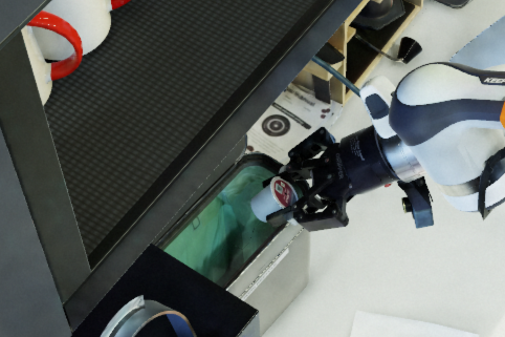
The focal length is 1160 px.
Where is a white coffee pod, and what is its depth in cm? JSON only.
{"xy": [273, 197], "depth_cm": 145.1}
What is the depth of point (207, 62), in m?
1.077
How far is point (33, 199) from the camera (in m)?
0.831
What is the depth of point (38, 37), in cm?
107.5
